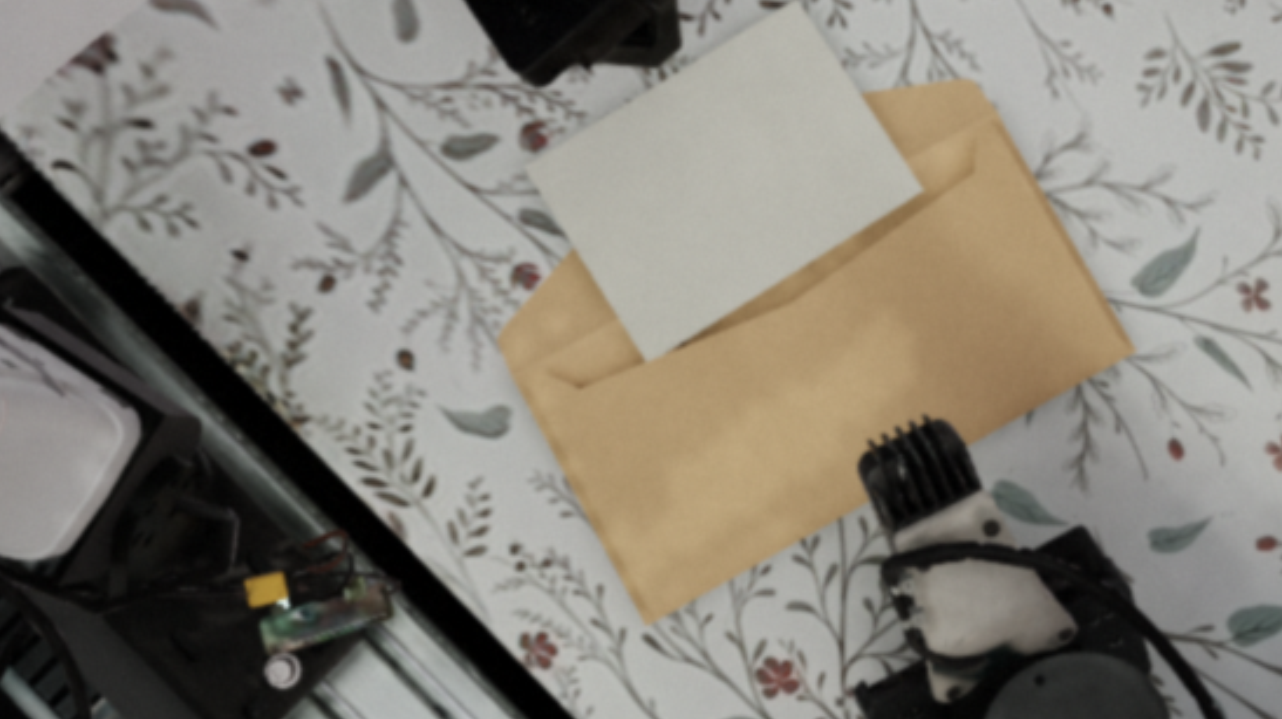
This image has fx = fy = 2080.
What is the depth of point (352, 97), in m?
0.840
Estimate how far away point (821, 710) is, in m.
0.799
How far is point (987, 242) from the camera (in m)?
0.823
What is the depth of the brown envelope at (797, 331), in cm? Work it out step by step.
Real size ≈ 21.8 cm
Endpoints: (560, 465), (1043, 194)
Size in the image = sqrt((1043 - 560)^2 + (465 - 194)^2) = 554 px
Distance from the camera = focal length * real size / size in the image = 2080 * 21.8 / 554 = 81.8 cm
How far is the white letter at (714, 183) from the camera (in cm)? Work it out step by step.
Real size ≈ 12.9 cm
Endpoints: (586, 265), (859, 93)
Size in the image = sqrt((859 - 586)^2 + (265 - 93)^2) = 323 px
Distance from the camera = focal length * real size / size in the image = 2080 * 12.9 / 323 = 83.1 cm
